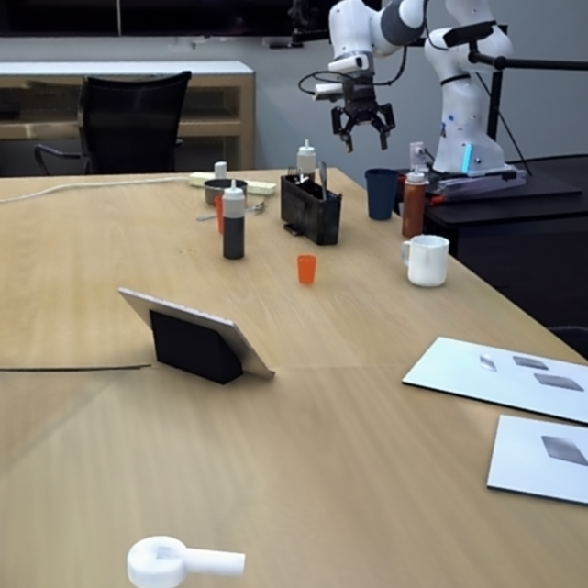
more distant: the chair at pixel (137, 144) or the black utensil caddy at pixel (323, 227)	the chair
distance camera to pixel (287, 204)	2.26 metres
greater camera distance (pixel (513, 410), the squeeze bottle at pixel (414, 216))	the squeeze bottle at pixel (414, 216)
the tablet at pixel (187, 347) z distance from camera	1.43 metres
closer to camera (pixel (310, 314) vs pixel (113, 230))	pixel (310, 314)
